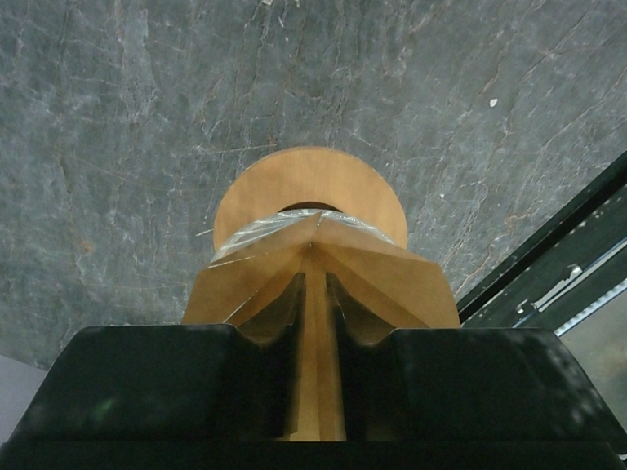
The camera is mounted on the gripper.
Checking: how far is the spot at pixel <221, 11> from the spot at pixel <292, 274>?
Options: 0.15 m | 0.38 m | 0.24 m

0.24 m

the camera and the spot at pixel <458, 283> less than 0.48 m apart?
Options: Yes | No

Yes

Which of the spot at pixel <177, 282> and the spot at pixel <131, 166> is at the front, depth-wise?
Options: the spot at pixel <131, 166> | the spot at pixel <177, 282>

the spot at pixel <131, 166>

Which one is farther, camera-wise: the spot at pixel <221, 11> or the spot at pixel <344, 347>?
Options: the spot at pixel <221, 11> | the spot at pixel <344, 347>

the spot at pixel <221, 11>

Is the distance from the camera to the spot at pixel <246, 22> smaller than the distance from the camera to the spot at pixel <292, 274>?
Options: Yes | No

No

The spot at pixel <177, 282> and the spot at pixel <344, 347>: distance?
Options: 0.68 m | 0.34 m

0.34 m

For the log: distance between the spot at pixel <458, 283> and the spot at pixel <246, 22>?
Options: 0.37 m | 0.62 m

0.37 m

